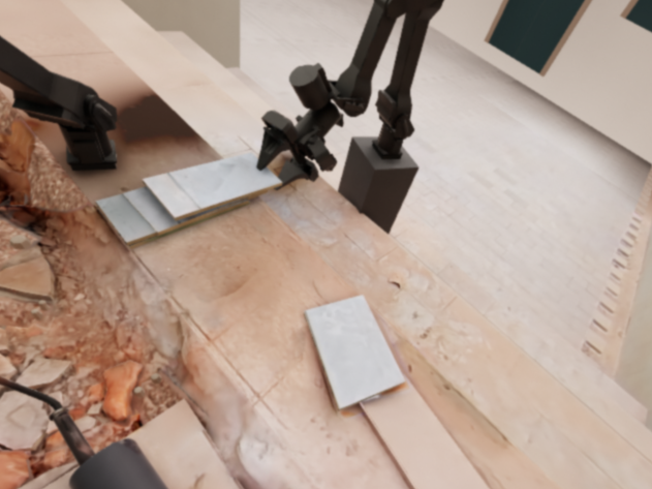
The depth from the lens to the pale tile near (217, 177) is 26.1 inches.
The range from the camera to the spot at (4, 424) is 18.0 inches.
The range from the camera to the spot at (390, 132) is 33.0 inches.
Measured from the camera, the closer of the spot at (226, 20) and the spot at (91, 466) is the spot at (91, 466).
